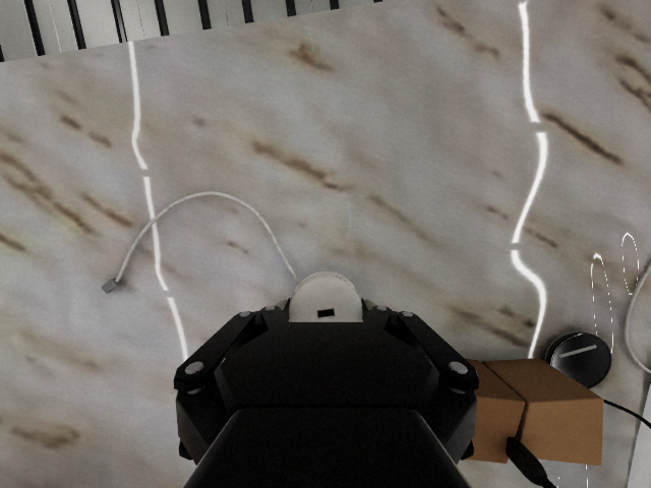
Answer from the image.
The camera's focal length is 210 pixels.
The depth at the light-brown block at (557, 423) is 0.172 meters.
The photo places the point at (625, 288) at a depth of 0.217 meters.
By my estimate, the point at (126, 27) is 0.199 meters from the camera.
The photo places the point at (583, 257) at a depth of 0.213 meters.
Seen from the camera, the point at (24, 355) lies at a depth of 0.226 meters.
Measured point to point, the point at (420, 196) and the light-brown block at (557, 423) are 0.215 meters apart.
